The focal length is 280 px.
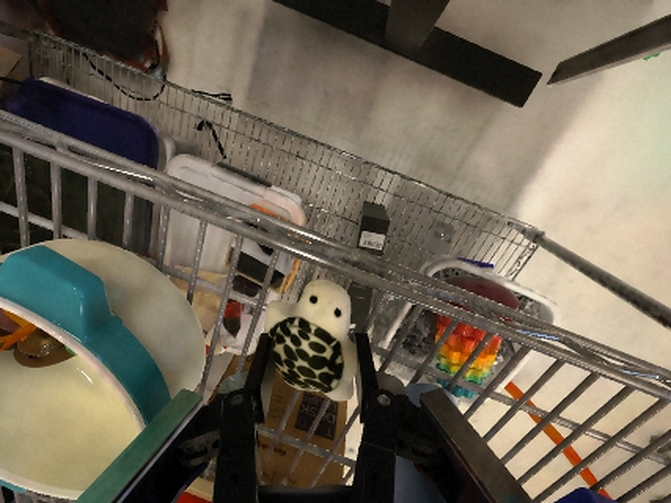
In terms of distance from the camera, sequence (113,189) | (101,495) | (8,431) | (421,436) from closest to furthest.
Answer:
1. (101,495)
2. (421,436)
3. (8,431)
4. (113,189)

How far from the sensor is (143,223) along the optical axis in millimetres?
550

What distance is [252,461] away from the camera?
84mm

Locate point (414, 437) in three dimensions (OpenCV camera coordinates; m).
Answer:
(0.029, 0.069, 0.104)

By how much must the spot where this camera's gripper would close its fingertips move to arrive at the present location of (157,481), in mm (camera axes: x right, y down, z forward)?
(-51, 29, -60)

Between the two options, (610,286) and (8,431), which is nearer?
(8,431)

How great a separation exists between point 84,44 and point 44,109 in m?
0.317

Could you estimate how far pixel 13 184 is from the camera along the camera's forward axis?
0.478 meters

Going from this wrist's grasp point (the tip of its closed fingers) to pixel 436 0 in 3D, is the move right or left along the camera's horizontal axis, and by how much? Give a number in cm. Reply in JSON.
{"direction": "right", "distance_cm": 15.1}

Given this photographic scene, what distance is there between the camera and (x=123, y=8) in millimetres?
645

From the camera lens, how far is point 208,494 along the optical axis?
0.714ft

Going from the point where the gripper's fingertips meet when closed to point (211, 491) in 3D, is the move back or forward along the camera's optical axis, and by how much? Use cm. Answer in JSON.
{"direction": "forward", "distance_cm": 6.3}

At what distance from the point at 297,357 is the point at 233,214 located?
0.267 ft

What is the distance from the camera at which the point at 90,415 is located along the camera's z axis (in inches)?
6.80

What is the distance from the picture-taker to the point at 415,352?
73.6 centimetres

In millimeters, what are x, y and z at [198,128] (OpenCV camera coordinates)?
(-399, -358, 803)

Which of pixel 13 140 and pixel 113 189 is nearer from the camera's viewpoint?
pixel 13 140

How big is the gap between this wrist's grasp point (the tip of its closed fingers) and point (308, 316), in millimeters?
32

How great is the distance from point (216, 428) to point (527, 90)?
32.40 inches

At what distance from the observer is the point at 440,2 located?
39.4 cm

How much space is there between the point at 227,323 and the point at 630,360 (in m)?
0.575

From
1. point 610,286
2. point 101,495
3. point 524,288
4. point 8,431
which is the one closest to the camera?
point 101,495

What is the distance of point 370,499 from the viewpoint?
0.077 metres

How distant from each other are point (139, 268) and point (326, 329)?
9.8 centimetres

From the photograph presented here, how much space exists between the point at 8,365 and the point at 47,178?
58.1cm

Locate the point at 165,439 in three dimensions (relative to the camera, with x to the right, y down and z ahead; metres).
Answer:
(-0.056, 0.061, 0.090)

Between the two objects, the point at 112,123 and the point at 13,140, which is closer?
the point at 13,140
